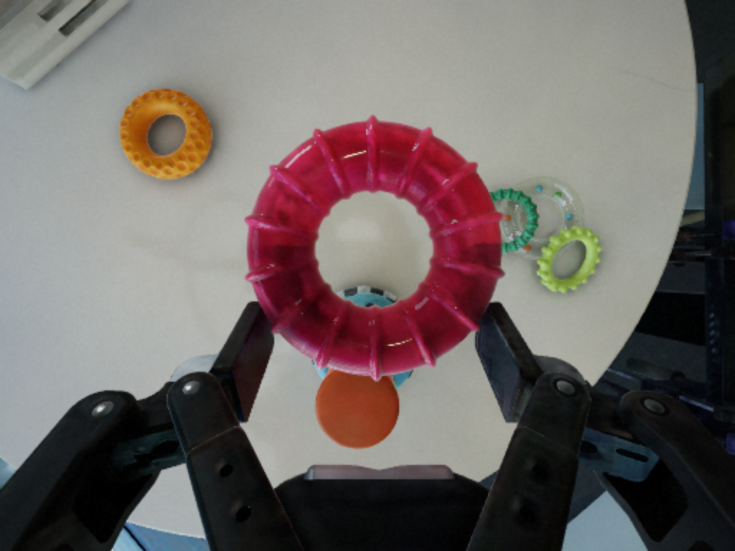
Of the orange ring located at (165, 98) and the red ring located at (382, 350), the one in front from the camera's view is the red ring.
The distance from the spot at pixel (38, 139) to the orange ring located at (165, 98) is 154 mm.
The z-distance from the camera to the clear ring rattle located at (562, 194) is 333 mm.
